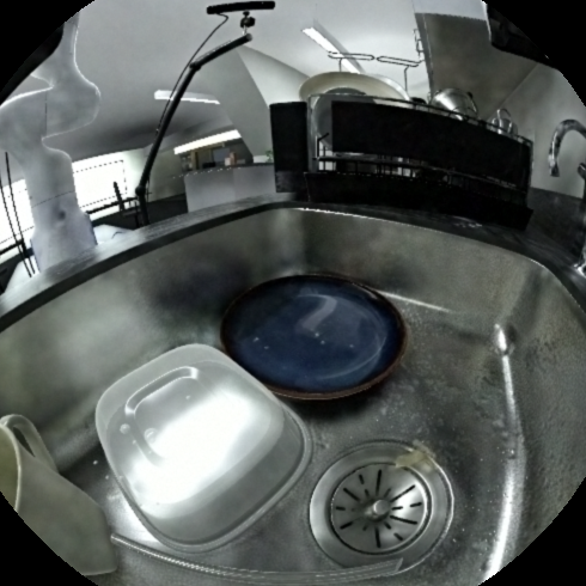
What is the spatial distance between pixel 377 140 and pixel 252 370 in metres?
0.331

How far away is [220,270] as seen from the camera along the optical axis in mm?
301

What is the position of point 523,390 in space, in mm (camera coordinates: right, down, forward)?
(252, 106, 162)

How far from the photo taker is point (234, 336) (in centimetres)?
27.0

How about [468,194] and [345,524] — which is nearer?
[345,524]

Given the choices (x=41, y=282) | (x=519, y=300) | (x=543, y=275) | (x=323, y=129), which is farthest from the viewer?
(x=323, y=129)

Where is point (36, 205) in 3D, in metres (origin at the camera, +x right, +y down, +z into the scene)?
(-0.470, -0.161, 0.238)

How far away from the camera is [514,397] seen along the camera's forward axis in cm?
16.6

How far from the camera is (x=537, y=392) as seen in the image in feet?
0.452

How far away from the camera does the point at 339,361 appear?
24.1cm

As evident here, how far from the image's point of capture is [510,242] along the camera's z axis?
20.8 cm

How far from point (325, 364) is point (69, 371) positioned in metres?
0.258

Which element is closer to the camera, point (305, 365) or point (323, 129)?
point (305, 365)

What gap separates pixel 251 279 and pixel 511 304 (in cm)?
37.9

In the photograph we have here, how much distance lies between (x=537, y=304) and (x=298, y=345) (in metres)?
0.308

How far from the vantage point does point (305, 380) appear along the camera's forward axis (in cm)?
21.9

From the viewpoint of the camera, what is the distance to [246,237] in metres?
0.327
